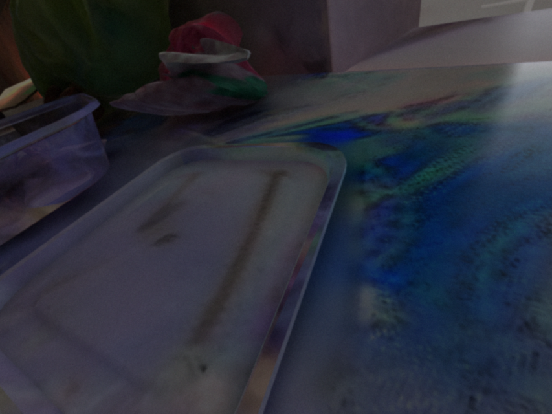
As seen in the photo, which lies farther from the camera: the tub lid located at (180, 292) or the surface at (49, 83)?
=> surface at (49, 83)
What is the distance between the camera and the surface at (18, 273), in millimetres? Leave out the unit.
=> 122
Relative to the camera, is the surface at (221, 369) nearer than the surface at (35, 37)?
=> yep
Let me check the distance from the surface at (86, 274) to the tub lid located at (180, 292). (in millimetres) Leave out the unit.
=> 53
what is distance of the surface at (149, 272) to the camera
(in millimetres) Leave out the unit.
=> 107
